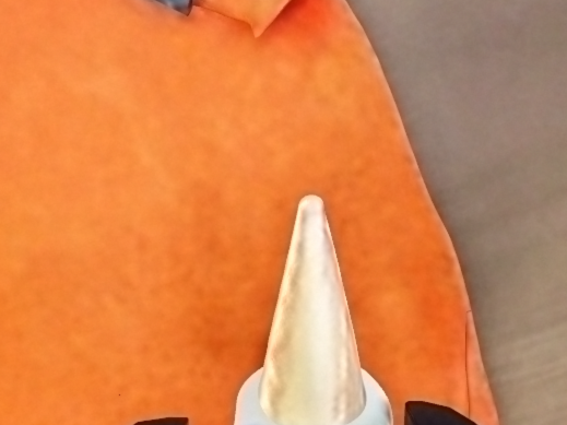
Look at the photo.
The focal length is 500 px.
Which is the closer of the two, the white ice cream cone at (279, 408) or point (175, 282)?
white ice cream cone at (279, 408)

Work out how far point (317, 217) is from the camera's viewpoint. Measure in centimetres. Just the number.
11.3

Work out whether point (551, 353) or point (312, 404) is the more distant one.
point (551, 353)

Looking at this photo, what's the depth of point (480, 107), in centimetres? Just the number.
14.9

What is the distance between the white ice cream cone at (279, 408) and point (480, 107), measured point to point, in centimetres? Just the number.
10.4

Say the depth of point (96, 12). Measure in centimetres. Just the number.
14.8

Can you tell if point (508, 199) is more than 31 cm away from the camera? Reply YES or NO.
NO

